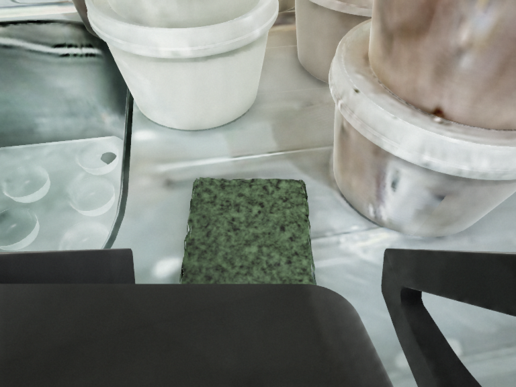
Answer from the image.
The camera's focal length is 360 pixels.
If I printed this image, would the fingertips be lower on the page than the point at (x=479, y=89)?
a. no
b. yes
b.

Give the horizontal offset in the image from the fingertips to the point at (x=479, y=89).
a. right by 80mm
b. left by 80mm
a.

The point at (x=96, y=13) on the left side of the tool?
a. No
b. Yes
b.

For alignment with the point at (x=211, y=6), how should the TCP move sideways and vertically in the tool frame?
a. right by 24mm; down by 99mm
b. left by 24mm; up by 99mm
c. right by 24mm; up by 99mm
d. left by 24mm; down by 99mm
b.

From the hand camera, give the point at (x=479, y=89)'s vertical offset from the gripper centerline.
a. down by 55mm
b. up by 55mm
b.

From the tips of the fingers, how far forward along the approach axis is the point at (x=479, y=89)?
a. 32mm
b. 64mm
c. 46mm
a.

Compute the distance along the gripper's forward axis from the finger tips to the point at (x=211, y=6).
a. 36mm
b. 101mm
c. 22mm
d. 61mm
b.

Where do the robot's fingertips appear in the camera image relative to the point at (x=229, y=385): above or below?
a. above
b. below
a.

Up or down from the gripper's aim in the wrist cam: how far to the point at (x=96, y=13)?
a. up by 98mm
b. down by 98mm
a.

